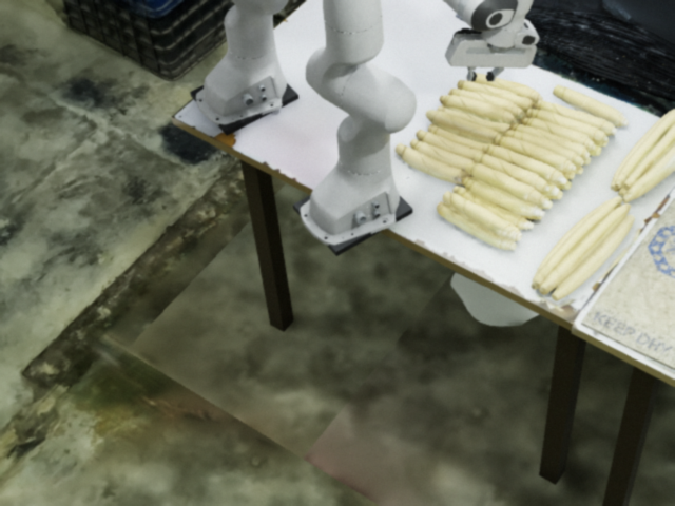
Please give distance of the black plastic sheet seen at x=638, y=101 from the pale dough roll seen at x=504, y=230. Tell me briefly. ~1.8 ft
Which is closer to the camera if you compare point x=469, y=333 and the pale dough roll seen at x=504, y=230? Tell me briefly. Looks like the pale dough roll seen at x=504, y=230.
Does the camera see point x=130, y=423 from a shorter distance than the black plastic sheet seen at x=638, y=101? Return a boolean. False
From where the camera stands, is point x=555, y=298 or point x=210, y=221 closer? Tell me briefly. That's point x=555, y=298.
In terms of distance to the camera, which is greater: point x=525, y=129 or point x=171, y=293? Tell me briefly. It would be point x=171, y=293.
Depth to point x=471, y=160, please. Tell me briefly. Roughly 8.8 ft from the viewpoint.
Next, the distance between point x=210, y=221 and point x=171, y=293. Tell me briefly. Somewhere around 1.0 ft.
